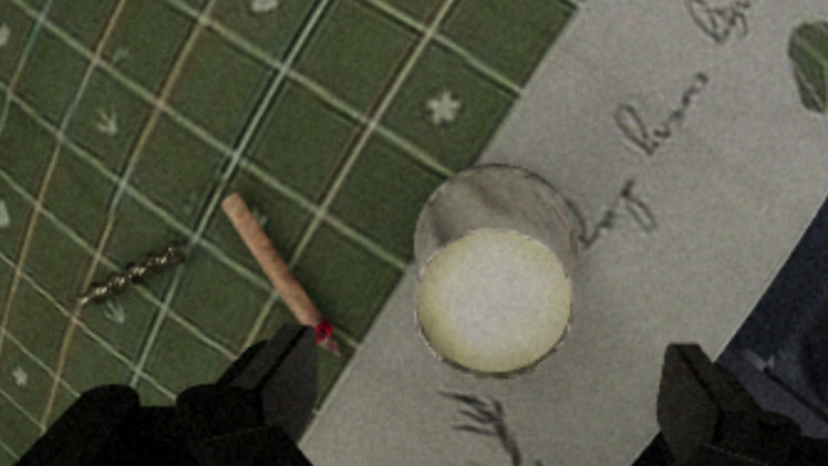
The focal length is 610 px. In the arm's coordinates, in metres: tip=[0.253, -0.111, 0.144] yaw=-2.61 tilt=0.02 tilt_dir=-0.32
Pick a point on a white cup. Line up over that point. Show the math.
White cup: at (469, 278)
Going straight down, the gripper lands at: (492, 302)
Offset right in the picture ≈ -0.008 m
Offset up in the picture ≈ 0.008 m
Picture right, in the arm's axes = (cos(yaw), sin(yaw)) = (cos(-2.61), sin(-2.61)) = (-0.862, -0.507)
Picture up, in the arm's axes = (-sin(yaw), cos(yaw)) = (0.507, -0.862)
Move = offset right · picture right + offset up · picture up = -0.008 · (-0.862, -0.507) + 0.008 · (0.507, -0.862) = (0.011, -0.003) m
New position = tip + move = (0.253, -0.111) + (0.011, -0.003) = (0.264, -0.114) m
Length of the move = √(0.011² + (-0.003)²) = 0.011 m
Lined up already (within 0.02 m)? 0.011 < 0.02, so yes
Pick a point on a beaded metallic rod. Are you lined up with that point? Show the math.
Beaded metallic rod: at (122, 278)
Going straight down, the gripper lands at: (492, 302)
Offset right in the picture ≈ -0.191 m
Offset up in the picture ≈ -0.028 m (as if seen from straight overhead; perspective puts the point's pixel above the landing spot)
Picture right, in the arm's axes = (cos(yaw), sin(yaw)) = (cos(-2.61), sin(-2.61)) = (-0.862, -0.507)
Picture up, in the arm's axes = (-sin(yaw), cos(yaw)) = (0.507, -0.862)
Move = offset right · picture right + offset up · picture up = -0.191 · (-0.862, -0.507) + (-0.028) · (0.507, -0.862) = (0.150, 0.121) m
New position = tip + move = (0.253, -0.111) + (0.150, 0.121) = (0.403, 0.010) m
Length of the move = √(0.150² + 0.121²) = 0.193 m
Lined up (within 0.02 m)? 0.193 ≥ 0.02, so no
